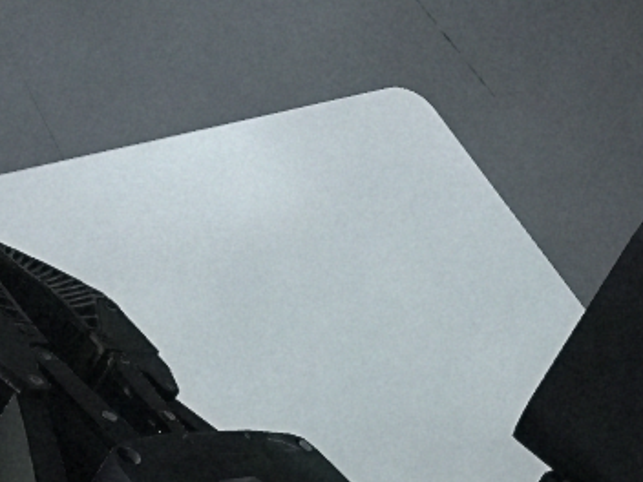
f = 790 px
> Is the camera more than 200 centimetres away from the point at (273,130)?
Nope.
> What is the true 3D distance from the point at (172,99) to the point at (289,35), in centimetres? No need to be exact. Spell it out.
Forty-six centimetres.
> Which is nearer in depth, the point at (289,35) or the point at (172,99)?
The point at (172,99).
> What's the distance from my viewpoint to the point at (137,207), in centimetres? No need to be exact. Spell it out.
Sixty-three centimetres.
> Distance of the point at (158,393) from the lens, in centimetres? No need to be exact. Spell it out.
Twenty-three centimetres.
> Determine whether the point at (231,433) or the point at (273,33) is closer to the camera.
The point at (231,433).
